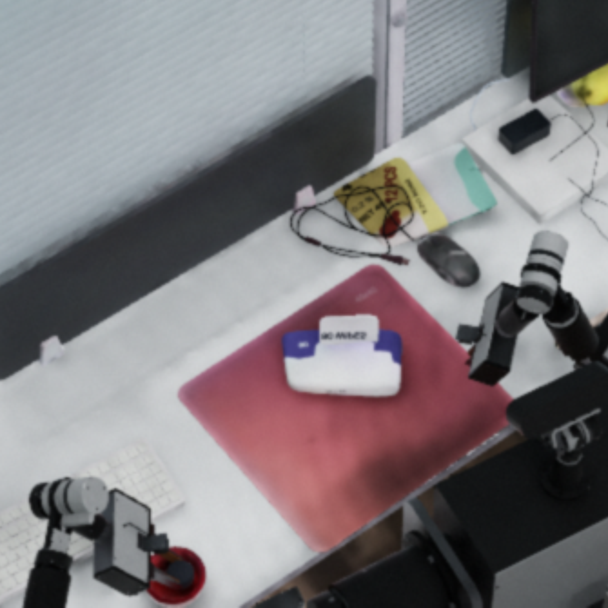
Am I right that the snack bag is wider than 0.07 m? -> Yes.
